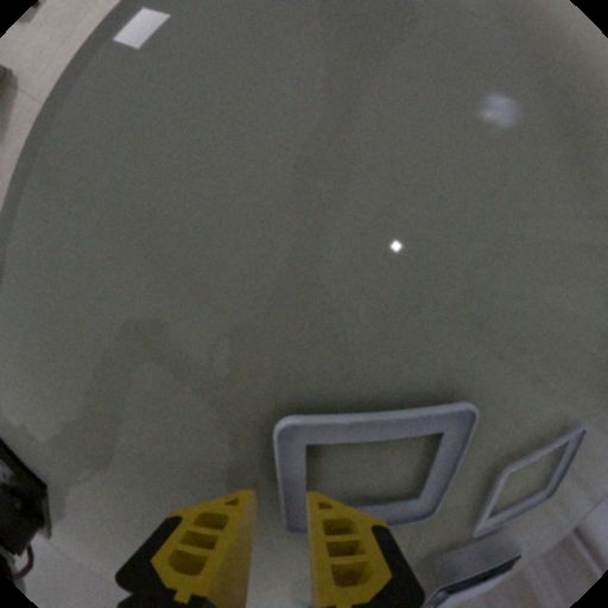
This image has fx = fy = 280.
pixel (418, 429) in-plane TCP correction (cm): right: 6 / up: 3
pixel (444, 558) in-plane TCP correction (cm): right: 13 / down: 14
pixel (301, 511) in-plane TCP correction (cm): right: 1 / down: 3
